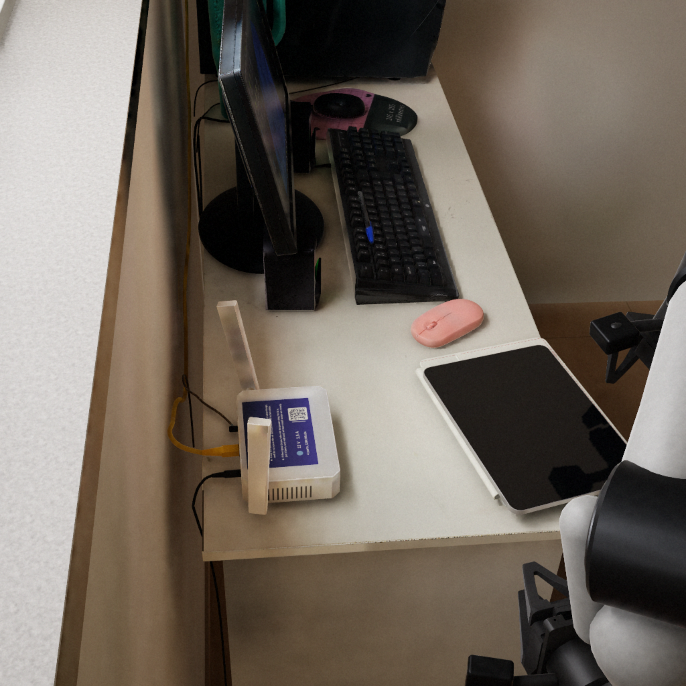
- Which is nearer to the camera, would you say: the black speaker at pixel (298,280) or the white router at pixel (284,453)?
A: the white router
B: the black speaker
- A
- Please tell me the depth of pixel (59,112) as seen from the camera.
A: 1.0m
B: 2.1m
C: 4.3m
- A
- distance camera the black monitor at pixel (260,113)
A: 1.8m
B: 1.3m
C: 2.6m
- B
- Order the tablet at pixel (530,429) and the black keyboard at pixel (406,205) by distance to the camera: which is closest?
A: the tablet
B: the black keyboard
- A
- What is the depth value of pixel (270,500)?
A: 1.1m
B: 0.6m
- A
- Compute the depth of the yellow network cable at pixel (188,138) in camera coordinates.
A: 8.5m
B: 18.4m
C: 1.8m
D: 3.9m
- C
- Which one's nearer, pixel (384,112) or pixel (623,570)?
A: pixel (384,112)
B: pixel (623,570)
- B
